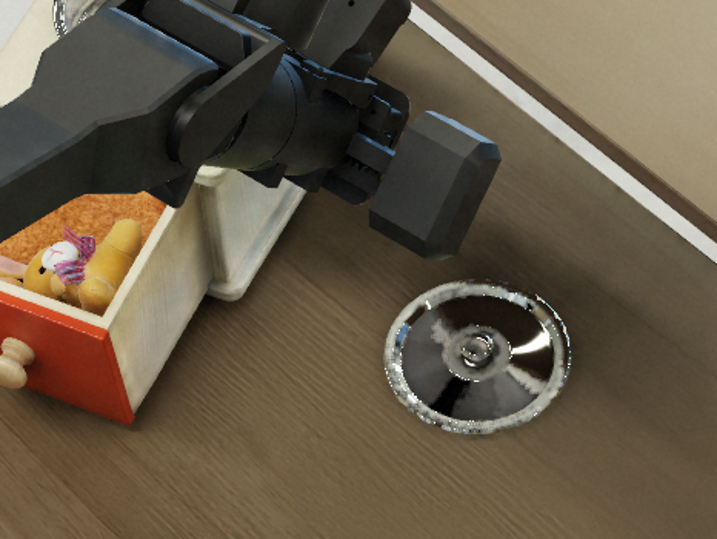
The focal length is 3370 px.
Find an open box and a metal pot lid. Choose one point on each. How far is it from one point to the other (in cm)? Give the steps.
Open box: at (91, 345), depth ≈ 170.7 cm
Metal pot lid: at (486, 338), depth ≈ 176.4 cm
Offset across the image ≈ 20.7 cm
Depth offset = 176.4 - 170.7 = 5.7 cm
Total distance = √(offset across the image² + depth offset²) = √(20.7² + 5.7²) = 21.5 cm
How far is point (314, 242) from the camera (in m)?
1.83
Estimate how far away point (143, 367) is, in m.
1.76
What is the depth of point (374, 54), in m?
1.59
